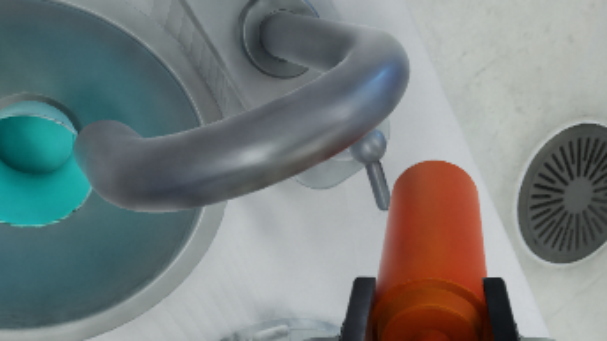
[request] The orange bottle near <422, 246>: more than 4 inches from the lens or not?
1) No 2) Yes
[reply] 2) Yes
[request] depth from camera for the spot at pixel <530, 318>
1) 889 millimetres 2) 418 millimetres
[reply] 2) 418 millimetres
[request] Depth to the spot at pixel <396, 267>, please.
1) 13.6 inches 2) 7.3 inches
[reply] 2) 7.3 inches
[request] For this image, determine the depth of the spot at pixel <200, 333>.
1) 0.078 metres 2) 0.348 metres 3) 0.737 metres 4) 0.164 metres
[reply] 2) 0.348 metres
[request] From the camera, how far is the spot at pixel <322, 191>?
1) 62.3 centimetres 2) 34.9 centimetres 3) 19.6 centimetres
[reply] 2) 34.9 centimetres
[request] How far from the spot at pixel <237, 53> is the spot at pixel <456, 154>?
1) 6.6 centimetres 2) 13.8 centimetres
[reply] 2) 13.8 centimetres
